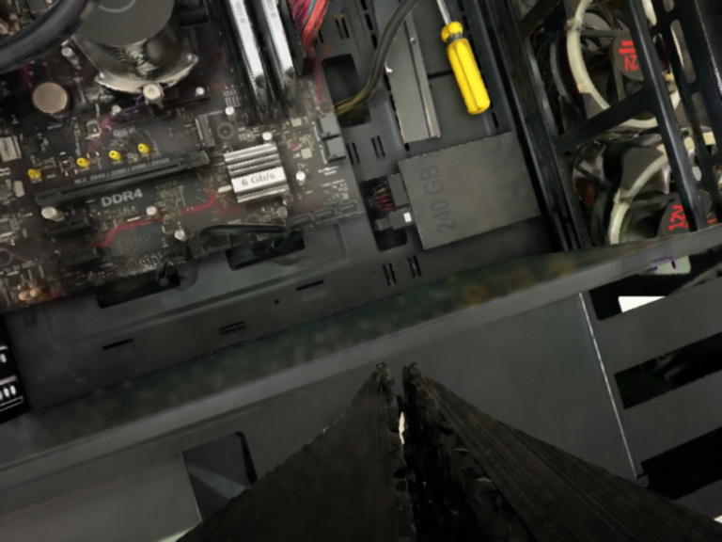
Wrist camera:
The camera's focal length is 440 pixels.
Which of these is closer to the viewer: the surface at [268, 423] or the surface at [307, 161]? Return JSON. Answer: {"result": "surface at [268, 423]"}
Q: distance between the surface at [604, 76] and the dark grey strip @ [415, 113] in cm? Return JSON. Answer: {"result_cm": 15.6}
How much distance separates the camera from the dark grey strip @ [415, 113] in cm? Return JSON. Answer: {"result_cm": 33.4}
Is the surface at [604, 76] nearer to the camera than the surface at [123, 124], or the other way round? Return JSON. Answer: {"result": "surface at [123, 124]"}
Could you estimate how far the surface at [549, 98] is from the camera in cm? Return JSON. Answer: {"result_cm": 37.1}
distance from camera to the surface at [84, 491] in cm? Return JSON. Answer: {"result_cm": 14.3}
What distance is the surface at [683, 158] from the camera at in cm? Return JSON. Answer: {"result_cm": 22.3}
